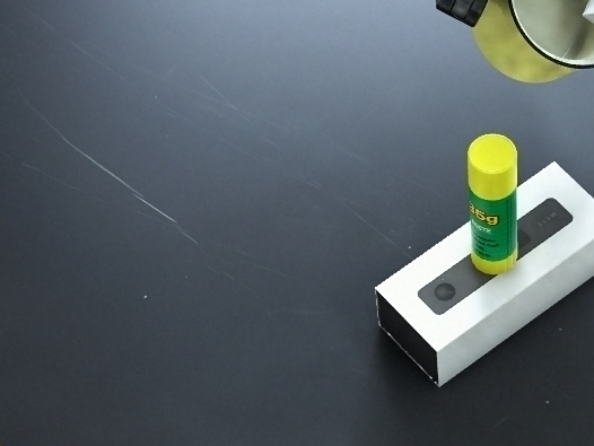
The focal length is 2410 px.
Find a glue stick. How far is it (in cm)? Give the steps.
Location: (490, 236)
Opposite edges: (471, 230), (517, 228)
Apparent size = sqrt((517 - 471)^2 + (230 - 228)^2) = 46 px
Physical size: about 2.9 cm
Depth = focal length * physical size / apparent size = 2410 * 2.9 / 46 = 151.9 cm
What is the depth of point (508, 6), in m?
1.53
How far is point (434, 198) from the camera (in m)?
1.65
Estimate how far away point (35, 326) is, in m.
1.62
